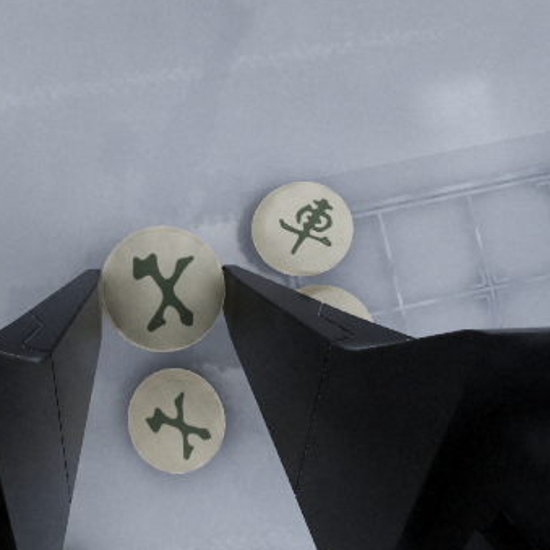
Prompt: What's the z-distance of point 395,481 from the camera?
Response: I'd say 6.0 cm.

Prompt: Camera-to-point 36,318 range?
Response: It's about 6.0 cm away.

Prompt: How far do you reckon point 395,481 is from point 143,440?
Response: It's about 9.8 cm.

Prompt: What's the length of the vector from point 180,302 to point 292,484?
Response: I'd say 4.7 cm.

